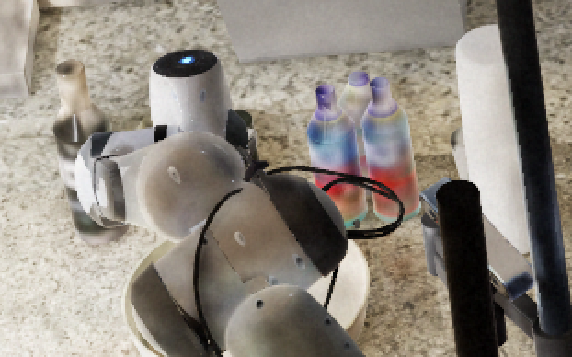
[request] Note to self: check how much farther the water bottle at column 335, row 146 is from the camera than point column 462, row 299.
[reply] 1.5 meters.
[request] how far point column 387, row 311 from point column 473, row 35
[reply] 0.3 meters.
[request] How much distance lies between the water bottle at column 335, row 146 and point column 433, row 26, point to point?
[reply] 0.2 meters.
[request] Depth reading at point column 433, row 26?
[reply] 4.6 meters.
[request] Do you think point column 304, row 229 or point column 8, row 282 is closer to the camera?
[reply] Point column 304, row 229.
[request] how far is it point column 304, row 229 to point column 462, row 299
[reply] 0.6 meters.
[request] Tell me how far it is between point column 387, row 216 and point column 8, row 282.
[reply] 0.5 meters.
